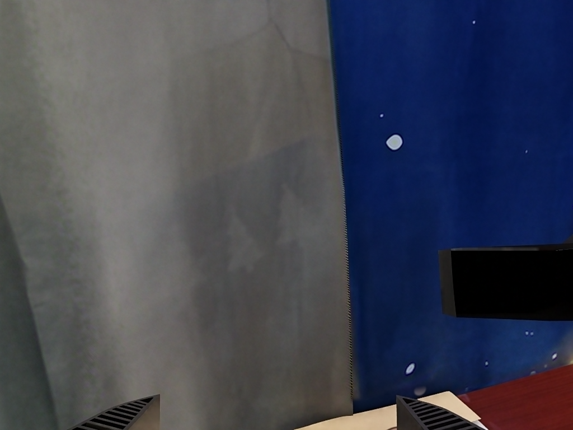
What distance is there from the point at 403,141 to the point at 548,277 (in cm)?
42.9

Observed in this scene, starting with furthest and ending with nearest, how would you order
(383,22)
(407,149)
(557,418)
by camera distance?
(557,418) → (407,149) → (383,22)

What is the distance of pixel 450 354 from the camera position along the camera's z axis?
19.40 inches

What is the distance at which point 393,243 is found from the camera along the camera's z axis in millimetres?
444

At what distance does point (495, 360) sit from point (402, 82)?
0.38 meters

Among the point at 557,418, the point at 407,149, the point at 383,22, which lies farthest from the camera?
the point at 557,418

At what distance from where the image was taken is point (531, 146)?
0.47 meters

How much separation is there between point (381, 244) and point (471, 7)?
26.8cm

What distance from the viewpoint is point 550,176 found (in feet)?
1.57

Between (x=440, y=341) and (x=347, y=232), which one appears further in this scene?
(x=440, y=341)

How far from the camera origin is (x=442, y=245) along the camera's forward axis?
1.504 feet

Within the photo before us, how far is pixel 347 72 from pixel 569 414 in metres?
0.46

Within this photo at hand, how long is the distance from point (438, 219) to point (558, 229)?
0.573 ft

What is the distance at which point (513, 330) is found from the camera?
51.4 centimetres

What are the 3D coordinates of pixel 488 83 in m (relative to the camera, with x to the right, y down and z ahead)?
(0.225, -0.146, 0.439)

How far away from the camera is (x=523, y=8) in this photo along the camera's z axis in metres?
0.43

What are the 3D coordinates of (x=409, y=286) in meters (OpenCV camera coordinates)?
(0.143, 0.084, 0.459)

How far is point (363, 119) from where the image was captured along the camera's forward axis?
0.41 m

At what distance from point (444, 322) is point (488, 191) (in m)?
0.17

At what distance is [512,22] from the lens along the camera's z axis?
434mm

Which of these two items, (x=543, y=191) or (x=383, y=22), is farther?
(x=543, y=191)

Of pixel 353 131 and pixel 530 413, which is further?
pixel 530 413

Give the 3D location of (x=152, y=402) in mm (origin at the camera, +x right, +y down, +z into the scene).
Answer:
(-51, 72, 151)
